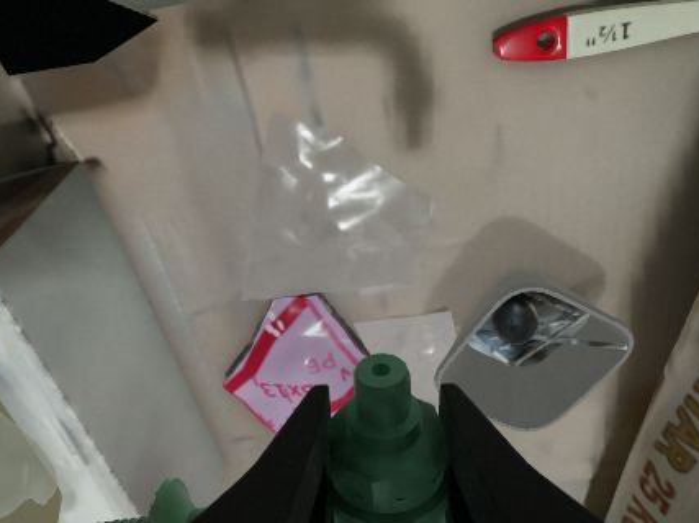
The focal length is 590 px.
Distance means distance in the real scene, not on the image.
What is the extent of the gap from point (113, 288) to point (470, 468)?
271mm

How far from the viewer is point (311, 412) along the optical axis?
0.098m

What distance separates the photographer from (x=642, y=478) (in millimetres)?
357

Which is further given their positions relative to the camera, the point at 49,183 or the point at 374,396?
the point at 49,183

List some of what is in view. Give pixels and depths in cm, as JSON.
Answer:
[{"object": "black oval disc", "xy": [527, 324], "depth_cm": 33.3}, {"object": "paintbrush", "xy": [693, 18], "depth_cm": 25.2}]

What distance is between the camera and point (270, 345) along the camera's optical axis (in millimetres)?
355

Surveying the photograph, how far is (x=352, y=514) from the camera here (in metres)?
0.100

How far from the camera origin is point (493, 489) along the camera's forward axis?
0.238ft

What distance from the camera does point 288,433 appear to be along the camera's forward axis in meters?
0.090

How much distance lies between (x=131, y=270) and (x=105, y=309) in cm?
4.0

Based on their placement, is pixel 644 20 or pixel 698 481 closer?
pixel 644 20

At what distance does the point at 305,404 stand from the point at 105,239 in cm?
24.6

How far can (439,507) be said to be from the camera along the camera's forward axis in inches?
3.98

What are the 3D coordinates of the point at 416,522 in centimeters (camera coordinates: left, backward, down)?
(-1.1, -9.9, 4.4)

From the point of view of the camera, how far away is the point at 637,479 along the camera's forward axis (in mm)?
363

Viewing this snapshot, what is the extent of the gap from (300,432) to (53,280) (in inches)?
8.34

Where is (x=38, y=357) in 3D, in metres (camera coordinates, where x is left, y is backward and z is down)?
(0.128, -0.244, 0.039)
